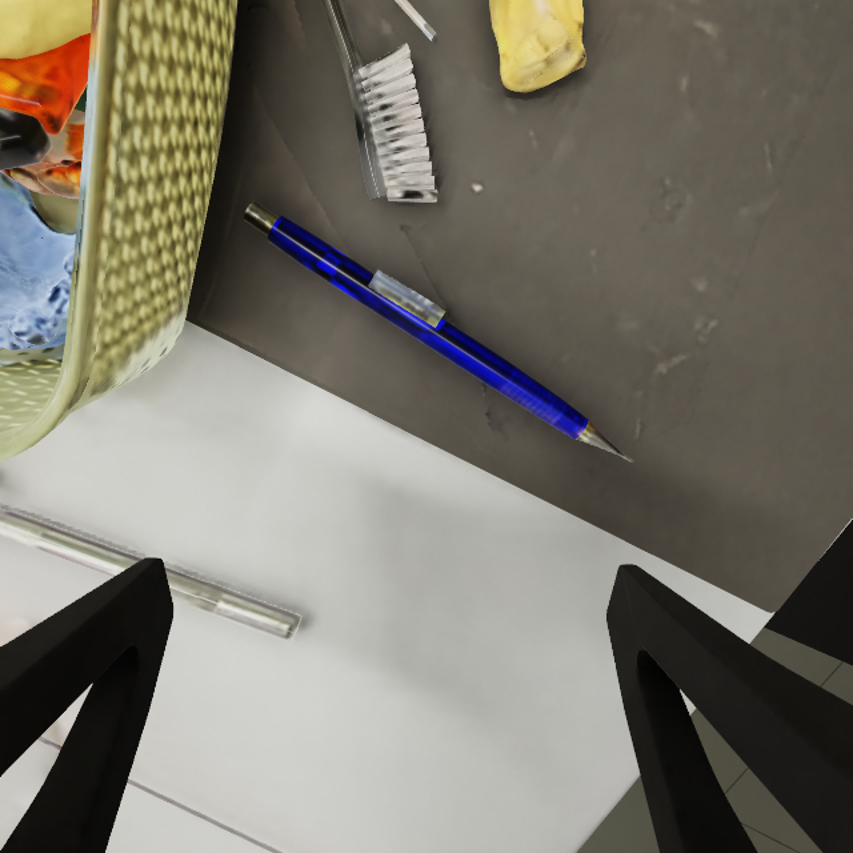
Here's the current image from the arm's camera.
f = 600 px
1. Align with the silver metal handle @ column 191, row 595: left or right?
left
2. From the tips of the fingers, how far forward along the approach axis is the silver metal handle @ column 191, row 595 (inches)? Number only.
3.1
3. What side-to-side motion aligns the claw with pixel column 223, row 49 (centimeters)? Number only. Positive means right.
-4.1
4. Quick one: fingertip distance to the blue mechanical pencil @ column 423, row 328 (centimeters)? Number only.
9.4
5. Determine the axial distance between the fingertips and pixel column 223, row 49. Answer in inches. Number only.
3.7
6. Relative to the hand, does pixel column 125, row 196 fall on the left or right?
left
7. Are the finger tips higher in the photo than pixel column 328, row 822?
yes
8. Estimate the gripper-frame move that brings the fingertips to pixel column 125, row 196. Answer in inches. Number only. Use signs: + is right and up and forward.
[-2.1, 2.4, 1.9]
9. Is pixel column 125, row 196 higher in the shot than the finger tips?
yes
